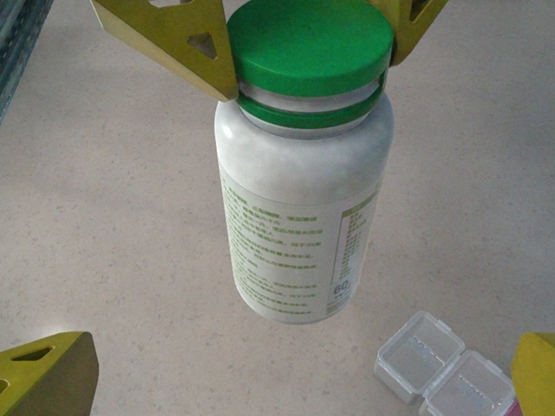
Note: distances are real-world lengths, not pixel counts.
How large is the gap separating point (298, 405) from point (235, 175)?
0.165 metres

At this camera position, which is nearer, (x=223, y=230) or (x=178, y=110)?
(x=223, y=230)

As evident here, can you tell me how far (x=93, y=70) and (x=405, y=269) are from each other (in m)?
0.333

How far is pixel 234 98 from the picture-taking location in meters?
0.110

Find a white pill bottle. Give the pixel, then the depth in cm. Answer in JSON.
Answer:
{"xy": [278, 162], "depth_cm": 11.6}

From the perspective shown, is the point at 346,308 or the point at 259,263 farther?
the point at 346,308

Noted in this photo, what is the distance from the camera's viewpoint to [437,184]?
0.345 meters

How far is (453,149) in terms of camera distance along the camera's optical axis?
0.368 metres

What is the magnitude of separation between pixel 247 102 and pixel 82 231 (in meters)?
0.248

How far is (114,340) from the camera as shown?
0.894ft

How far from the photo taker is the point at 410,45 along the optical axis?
115mm

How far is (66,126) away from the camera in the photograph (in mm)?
394

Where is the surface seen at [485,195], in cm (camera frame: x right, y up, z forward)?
(14.5, 0.9, 33.8)

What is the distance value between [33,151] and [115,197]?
0.091 m

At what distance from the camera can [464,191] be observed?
0.340 meters

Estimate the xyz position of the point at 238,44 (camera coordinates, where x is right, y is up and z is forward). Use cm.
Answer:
(-0.9, 3.7, 10.8)

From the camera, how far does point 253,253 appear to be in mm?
149

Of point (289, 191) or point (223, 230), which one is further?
point (223, 230)
